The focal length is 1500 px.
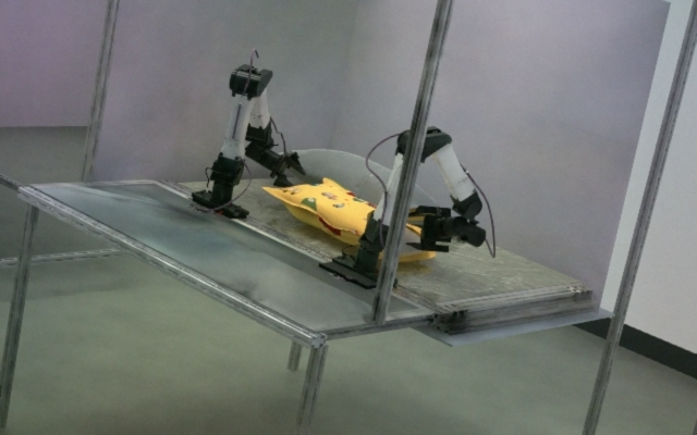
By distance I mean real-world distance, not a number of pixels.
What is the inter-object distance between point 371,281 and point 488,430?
145.2cm

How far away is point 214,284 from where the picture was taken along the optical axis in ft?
12.545

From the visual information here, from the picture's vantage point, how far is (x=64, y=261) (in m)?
5.727

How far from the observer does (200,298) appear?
610.7 centimetres

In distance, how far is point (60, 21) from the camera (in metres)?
5.352

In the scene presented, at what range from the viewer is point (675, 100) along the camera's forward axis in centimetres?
439.8

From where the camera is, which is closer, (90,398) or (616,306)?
(616,306)

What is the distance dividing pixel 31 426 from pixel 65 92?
1.408 meters

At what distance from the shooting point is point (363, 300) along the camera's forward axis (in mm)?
3919

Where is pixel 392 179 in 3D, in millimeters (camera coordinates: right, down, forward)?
(120, -102, 4083)

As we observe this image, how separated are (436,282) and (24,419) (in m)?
1.382

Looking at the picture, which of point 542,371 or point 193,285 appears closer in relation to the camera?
point 193,285

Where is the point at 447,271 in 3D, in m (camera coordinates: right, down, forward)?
(0.288, 0.157, 4.376)

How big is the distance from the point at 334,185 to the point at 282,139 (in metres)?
0.259

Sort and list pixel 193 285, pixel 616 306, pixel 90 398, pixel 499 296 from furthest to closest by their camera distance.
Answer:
1. pixel 90 398
2. pixel 616 306
3. pixel 499 296
4. pixel 193 285

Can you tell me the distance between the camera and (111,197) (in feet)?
14.458

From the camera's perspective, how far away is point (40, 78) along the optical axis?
211.35 inches
